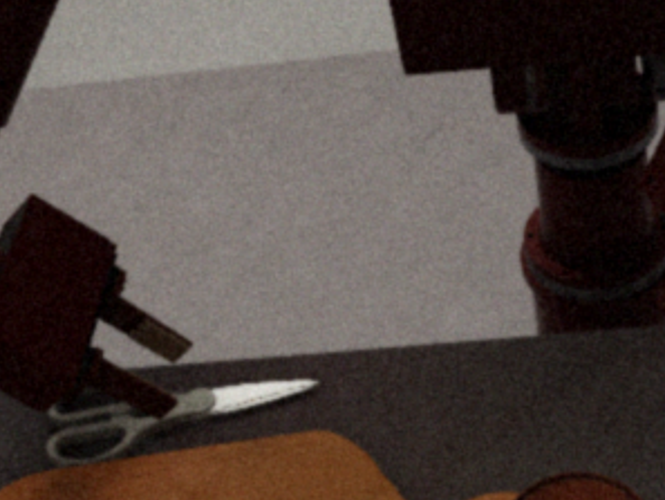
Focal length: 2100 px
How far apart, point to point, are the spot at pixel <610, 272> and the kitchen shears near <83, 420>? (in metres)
0.54 m.
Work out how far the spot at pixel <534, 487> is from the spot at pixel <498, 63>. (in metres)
0.48 m.
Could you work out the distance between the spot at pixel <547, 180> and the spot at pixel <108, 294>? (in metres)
0.47 m.
